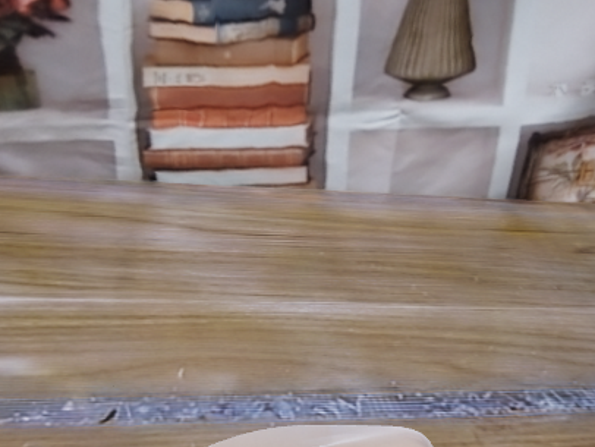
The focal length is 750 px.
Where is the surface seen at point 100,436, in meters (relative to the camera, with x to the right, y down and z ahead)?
(-0.097, 0.105, 0.370)

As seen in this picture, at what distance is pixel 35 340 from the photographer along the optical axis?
0.428 meters

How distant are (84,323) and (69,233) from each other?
107 millimetres

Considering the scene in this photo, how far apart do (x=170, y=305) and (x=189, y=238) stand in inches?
3.41

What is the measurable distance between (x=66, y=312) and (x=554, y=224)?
41.6 centimetres

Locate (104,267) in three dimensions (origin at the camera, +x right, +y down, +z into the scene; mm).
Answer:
(-128, 29, 502)

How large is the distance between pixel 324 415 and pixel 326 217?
23.1cm

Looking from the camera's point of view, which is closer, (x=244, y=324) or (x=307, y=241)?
(x=244, y=324)

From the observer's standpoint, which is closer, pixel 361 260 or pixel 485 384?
pixel 485 384

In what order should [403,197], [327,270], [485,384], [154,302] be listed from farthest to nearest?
[403,197] → [327,270] → [154,302] → [485,384]

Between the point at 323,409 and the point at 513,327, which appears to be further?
the point at 513,327

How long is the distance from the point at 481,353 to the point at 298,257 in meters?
0.149

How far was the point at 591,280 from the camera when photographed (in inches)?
22.57

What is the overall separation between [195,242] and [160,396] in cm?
16.5

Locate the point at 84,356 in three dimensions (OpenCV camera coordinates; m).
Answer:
(-0.119, 0.074, 0.421)

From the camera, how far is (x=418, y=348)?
46.8cm

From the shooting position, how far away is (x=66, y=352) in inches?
16.62

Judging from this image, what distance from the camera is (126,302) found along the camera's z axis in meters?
0.471

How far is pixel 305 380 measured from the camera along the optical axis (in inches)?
16.82

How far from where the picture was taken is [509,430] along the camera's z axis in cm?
41.2

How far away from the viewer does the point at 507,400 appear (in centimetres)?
43.4

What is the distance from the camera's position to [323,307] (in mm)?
495

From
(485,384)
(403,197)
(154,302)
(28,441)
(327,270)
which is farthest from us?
(403,197)
